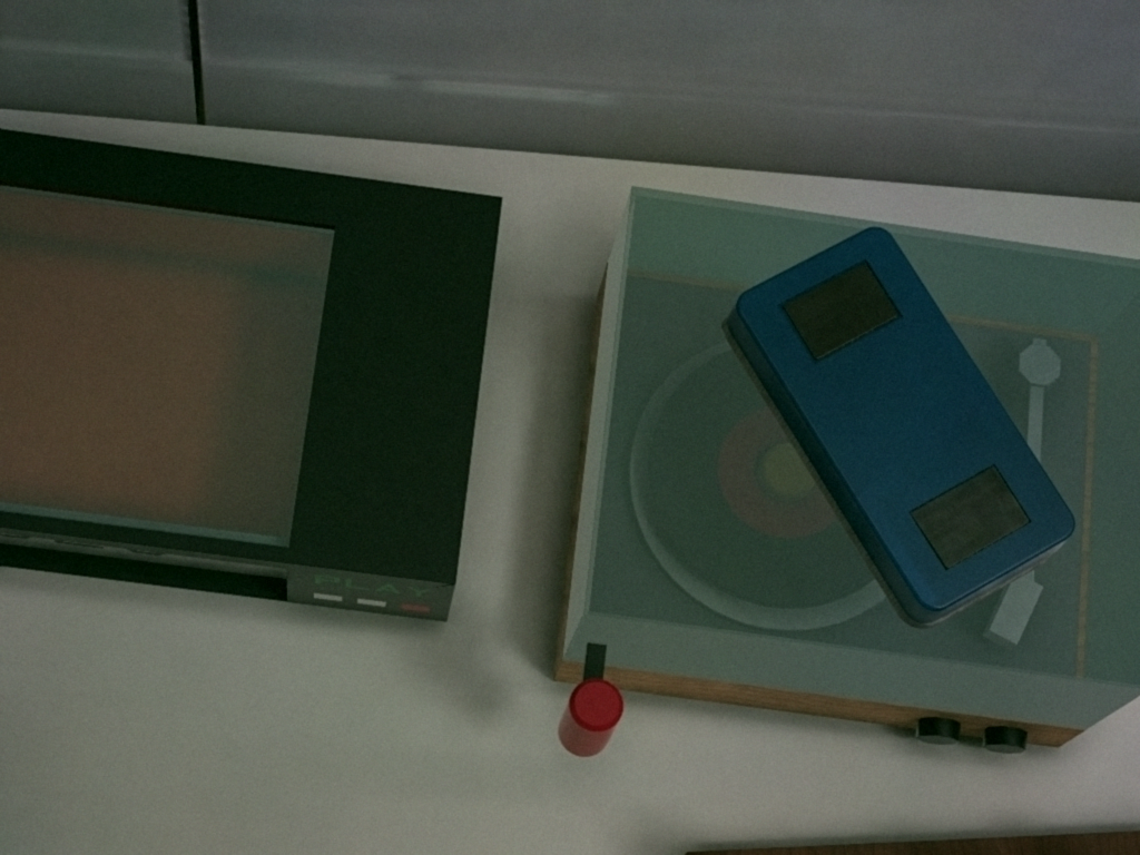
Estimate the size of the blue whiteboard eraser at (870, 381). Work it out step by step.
Physical size: about 11.1 cm
Endpoints: (797, 264), (1000, 588)
Size in the image = sqrt((1000 - 797)^2 + (588 - 264)^2) = 382 px
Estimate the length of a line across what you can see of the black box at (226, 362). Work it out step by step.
Physical size: about 13.9 cm
Endpoints: (198, 591), (252, 162)
Size in the image = sqrt((252 - 198)^2 + (591 - 162)^2) = 432 px
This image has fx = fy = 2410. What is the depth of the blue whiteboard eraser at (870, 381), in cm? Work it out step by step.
Depth = focal length * physical size / size in the image = 2410 * 11.1 / 382 = 70.0 cm
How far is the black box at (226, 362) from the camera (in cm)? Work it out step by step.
Depth = focal length * physical size / size in the image = 2410 * 13.9 / 432 = 77.5 cm
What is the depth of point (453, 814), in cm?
76.5
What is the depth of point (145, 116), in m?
0.87
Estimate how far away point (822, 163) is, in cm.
89.3
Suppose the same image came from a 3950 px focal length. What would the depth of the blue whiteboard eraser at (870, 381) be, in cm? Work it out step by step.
Depth = focal length * physical size / size in the image = 3950 * 11.1 / 382 = 114.8 cm
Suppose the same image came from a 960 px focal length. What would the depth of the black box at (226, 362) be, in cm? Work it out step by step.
Depth = focal length * physical size / size in the image = 960 * 13.9 / 432 = 30.9 cm
